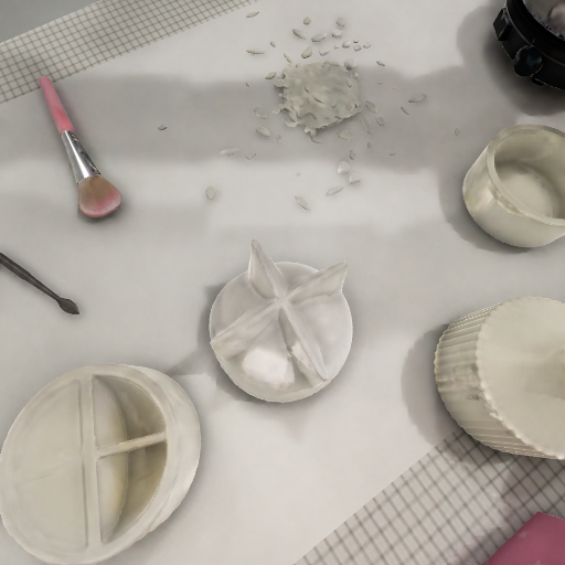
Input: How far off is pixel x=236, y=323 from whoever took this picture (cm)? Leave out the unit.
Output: 16.1
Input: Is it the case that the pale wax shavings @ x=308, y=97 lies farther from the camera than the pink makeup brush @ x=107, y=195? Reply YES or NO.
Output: YES
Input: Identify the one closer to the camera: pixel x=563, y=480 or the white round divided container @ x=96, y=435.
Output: white round divided container @ x=96, y=435
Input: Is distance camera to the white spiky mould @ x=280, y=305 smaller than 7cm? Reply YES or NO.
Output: NO
